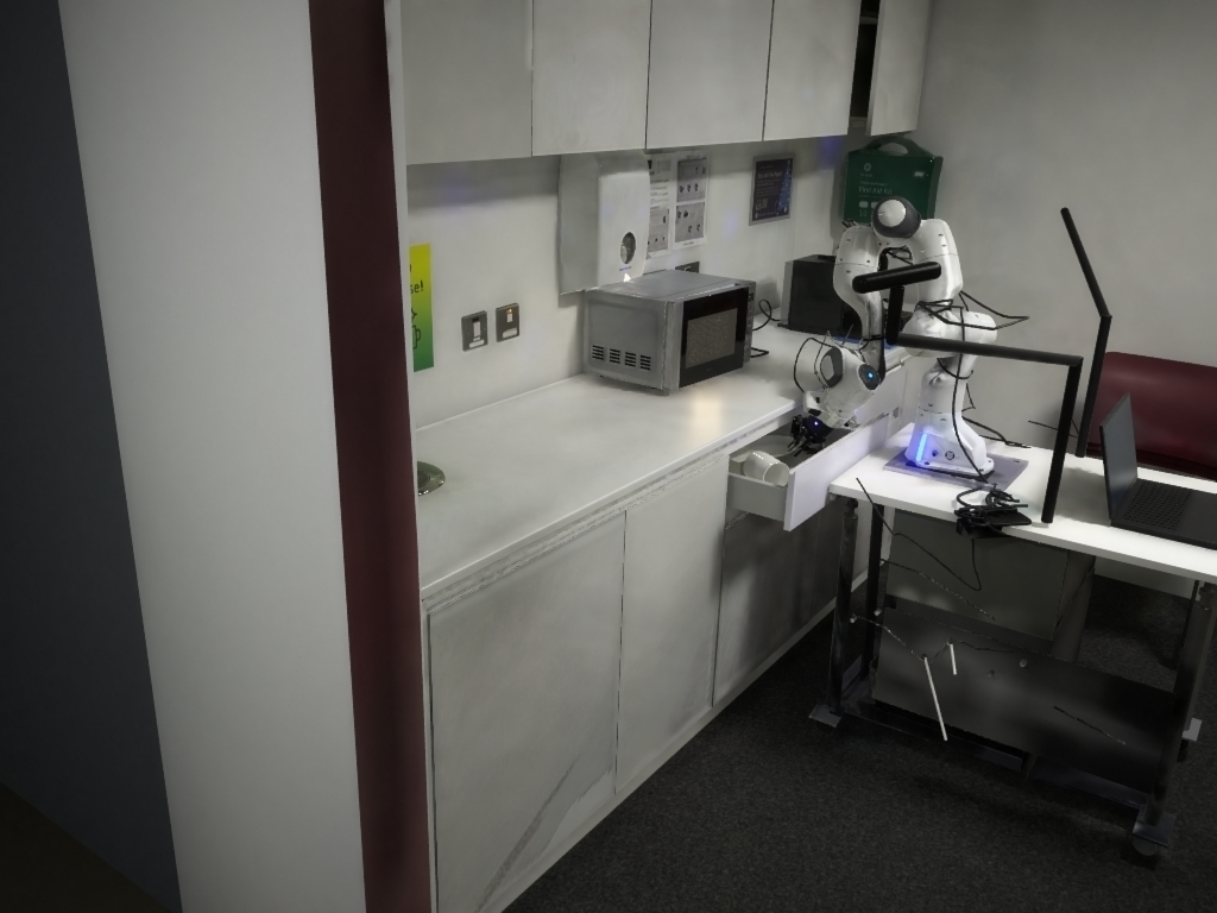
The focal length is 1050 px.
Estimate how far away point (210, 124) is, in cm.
145.9
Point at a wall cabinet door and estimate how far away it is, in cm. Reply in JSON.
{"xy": [906, 27], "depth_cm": 348.0}
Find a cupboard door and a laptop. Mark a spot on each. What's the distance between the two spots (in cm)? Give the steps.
Cupboard door: pixel (676, 589), depth ≈ 246.0 cm
Laptop: pixel (1149, 511), depth ≈ 244.1 cm
Difference across the image ≈ 111.9 cm
Depth difference = 246.0 - 244.1 = 1.9 cm
Straight-line distance = √(difference across the image² + depth difference²) = √(111.9² + 1.9²) = 111.9 cm
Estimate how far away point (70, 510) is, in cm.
200.2
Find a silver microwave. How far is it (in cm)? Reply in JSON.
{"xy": [666, 339], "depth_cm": 272.3}
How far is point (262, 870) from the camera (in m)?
1.938
